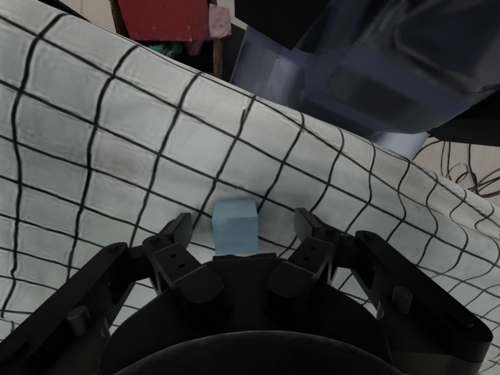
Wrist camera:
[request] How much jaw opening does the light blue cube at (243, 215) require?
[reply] Something like 35mm.
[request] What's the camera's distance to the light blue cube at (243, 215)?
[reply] The light blue cube at (243, 215) sits about 136mm away.
